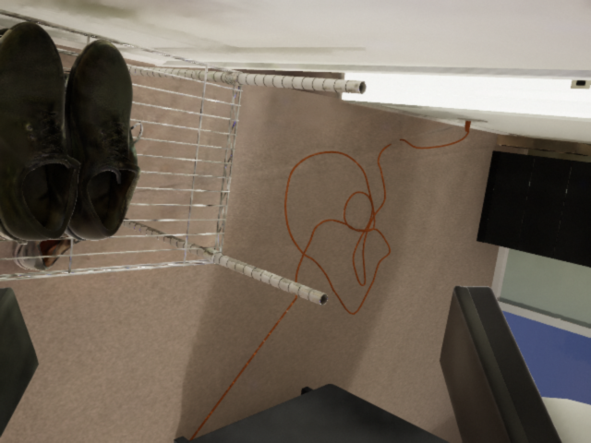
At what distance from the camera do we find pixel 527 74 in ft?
3.060

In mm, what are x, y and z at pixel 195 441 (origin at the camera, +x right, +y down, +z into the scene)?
(-349, 766, 1934)

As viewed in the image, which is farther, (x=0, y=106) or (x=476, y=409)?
(x=0, y=106)

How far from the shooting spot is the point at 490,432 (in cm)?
8.7

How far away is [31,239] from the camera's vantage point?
81.5 centimetres

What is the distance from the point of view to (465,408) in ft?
0.328

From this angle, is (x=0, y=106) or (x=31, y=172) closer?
(x=0, y=106)

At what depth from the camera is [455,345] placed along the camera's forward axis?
4.18 inches

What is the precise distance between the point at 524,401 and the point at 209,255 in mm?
1129

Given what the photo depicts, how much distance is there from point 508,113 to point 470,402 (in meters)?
1.954

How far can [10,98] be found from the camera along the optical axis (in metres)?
0.766

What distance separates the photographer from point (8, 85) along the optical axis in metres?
0.763

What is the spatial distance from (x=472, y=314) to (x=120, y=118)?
848 mm

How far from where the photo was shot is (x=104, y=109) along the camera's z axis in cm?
85.3

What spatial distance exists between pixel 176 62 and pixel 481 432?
5.247 feet

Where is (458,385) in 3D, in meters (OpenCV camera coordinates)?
(0.031, 0.031, 0.104)

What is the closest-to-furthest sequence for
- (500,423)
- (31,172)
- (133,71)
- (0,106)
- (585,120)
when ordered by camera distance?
(500,423) → (0,106) → (31,172) → (133,71) → (585,120)
